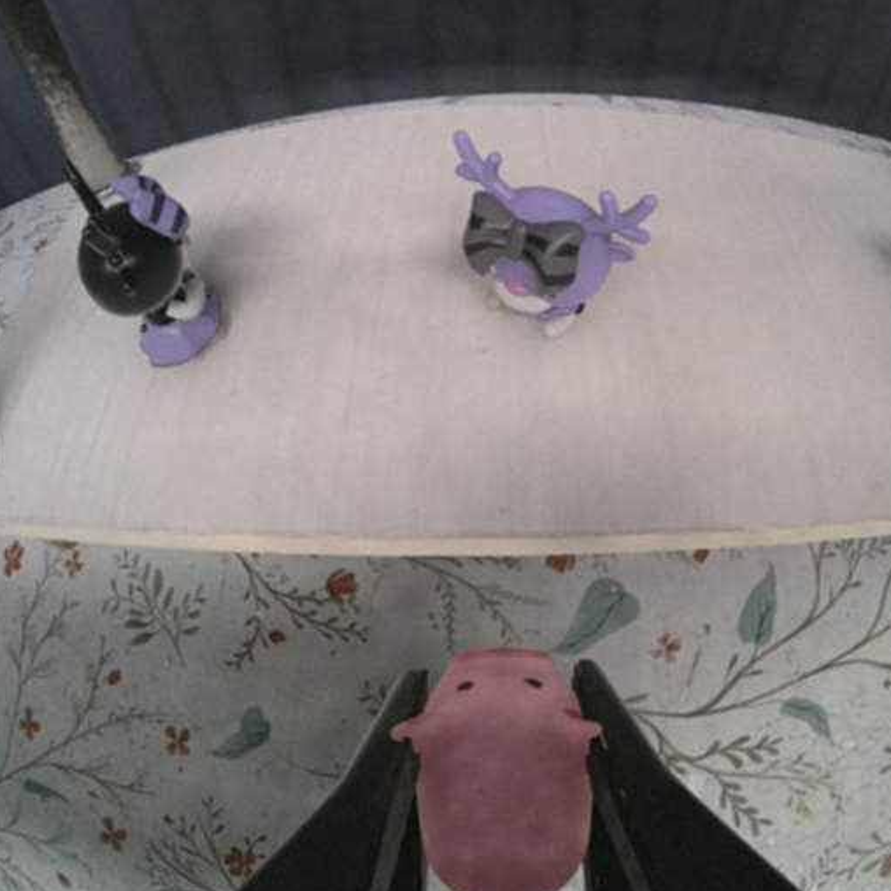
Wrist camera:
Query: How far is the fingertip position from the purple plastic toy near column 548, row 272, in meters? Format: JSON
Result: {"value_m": 0.09}
